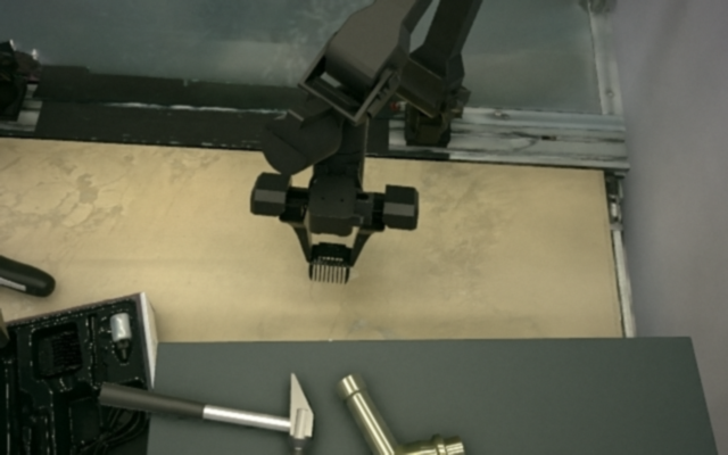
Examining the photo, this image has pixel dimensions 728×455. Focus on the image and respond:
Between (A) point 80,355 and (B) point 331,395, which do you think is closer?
(B) point 331,395

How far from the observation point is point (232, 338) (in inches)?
37.19

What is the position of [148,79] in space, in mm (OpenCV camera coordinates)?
(-317, -218, 1117)

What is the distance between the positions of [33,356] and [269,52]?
21.54 inches

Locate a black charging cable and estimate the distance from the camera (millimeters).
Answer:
(129, 418), 866 millimeters

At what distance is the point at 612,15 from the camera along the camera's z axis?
3.906 feet

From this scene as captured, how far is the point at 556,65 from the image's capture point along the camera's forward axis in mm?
1151

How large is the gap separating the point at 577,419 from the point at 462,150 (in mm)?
551

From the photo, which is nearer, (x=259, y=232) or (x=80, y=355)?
(x=80, y=355)

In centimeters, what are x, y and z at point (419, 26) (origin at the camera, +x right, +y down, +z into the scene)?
(8.5, -31.1, 117.8)

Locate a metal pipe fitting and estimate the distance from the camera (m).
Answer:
(360, 406), 0.584 m

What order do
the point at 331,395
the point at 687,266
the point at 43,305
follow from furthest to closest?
the point at 43,305
the point at 687,266
the point at 331,395

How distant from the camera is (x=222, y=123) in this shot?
108.8 centimetres

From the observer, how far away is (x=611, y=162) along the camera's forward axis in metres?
1.078

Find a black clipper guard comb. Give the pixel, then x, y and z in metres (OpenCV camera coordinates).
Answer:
(336,249), at (-0.033, 0.026, 0.908)

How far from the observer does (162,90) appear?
110.9 centimetres

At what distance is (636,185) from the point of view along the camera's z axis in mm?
1046

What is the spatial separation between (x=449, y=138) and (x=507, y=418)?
537mm

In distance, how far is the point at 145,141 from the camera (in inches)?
42.16

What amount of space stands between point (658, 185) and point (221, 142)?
58.9 cm

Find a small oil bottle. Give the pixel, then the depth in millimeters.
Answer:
(118, 324), 887 millimeters
